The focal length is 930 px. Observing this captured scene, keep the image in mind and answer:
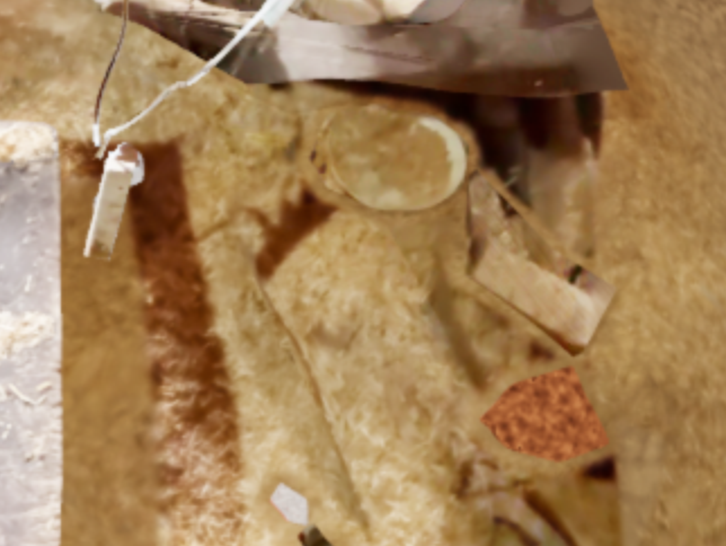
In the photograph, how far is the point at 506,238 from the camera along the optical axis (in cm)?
145.1

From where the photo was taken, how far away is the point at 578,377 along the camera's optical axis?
1372mm

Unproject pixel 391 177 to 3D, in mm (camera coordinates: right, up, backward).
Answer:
(48, 154, -1477)

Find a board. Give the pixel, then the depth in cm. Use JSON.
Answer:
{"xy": [501, 262], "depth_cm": 142.9}

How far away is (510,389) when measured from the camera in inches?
53.16

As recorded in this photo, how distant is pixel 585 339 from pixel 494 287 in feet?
0.506

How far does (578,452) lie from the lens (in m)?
1.346

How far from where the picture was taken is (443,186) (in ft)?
4.885

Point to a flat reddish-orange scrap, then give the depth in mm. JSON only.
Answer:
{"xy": [560, 434], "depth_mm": 1341}

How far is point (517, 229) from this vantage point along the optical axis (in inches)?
57.54

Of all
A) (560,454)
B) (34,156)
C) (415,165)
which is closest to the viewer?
(34,156)

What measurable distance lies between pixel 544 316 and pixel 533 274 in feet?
0.240

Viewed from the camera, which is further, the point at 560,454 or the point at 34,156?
the point at 560,454

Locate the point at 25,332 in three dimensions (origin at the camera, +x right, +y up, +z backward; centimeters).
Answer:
(-41.7, -7.3, -116.7)

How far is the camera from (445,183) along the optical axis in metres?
1.491

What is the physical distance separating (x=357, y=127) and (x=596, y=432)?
0.603 m

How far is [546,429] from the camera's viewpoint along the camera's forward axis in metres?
1.338

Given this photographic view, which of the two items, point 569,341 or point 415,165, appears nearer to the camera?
point 569,341

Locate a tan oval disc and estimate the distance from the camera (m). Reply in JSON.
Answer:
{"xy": [359, 145], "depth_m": 1.496}

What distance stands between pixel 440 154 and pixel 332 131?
0.181 meters
